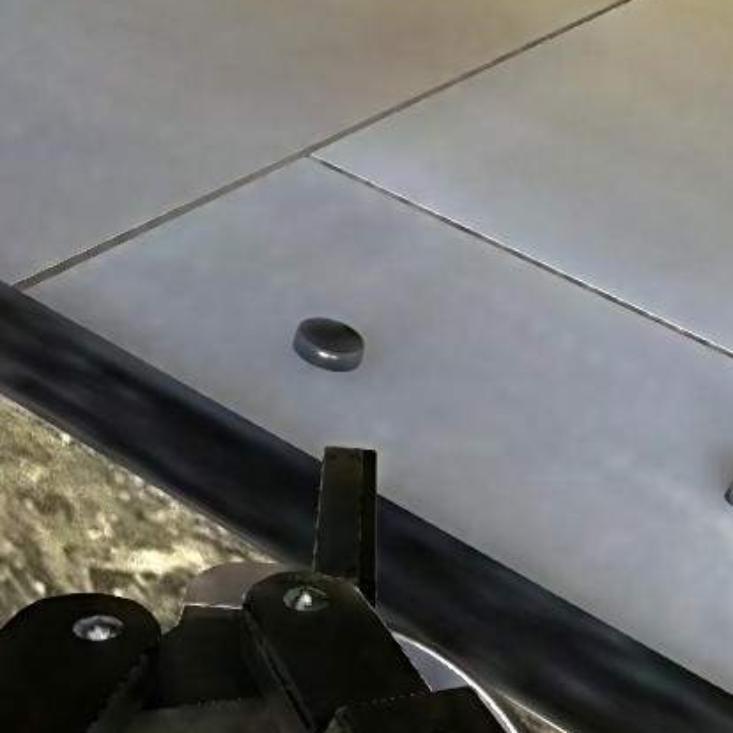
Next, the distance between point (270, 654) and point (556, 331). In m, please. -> Somewhere around 0.325 meters.
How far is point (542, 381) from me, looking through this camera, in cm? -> I'd say 39.8 centimeters.
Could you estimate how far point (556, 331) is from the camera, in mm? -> Around 426 millimeters.
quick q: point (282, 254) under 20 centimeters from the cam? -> no
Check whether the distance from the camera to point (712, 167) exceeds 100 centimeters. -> no
